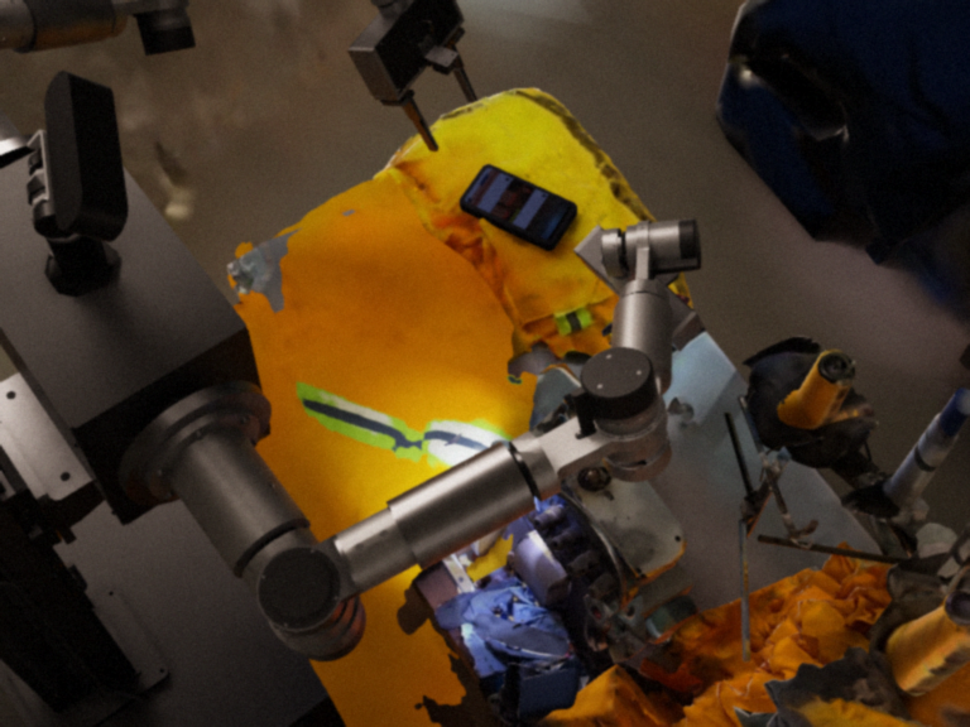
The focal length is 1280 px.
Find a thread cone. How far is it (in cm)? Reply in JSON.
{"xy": [937, 439], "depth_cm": 125.4}
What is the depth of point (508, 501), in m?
1.08
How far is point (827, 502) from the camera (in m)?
1.68
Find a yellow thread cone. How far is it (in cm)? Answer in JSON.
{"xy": [811, 395], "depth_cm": 140.2}
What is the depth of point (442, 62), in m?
1.59
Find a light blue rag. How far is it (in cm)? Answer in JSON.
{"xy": [494, 608], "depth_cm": 158.4}
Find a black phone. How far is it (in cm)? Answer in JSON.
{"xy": [518, 196], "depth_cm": 180.5}
